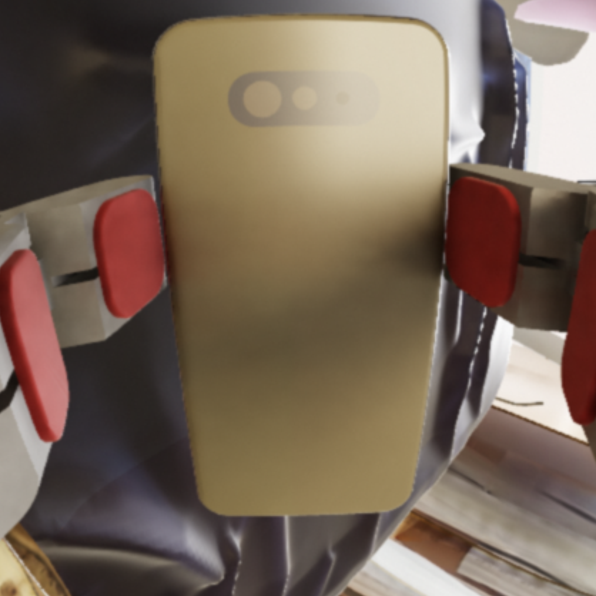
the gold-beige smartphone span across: 8.0 centimetres
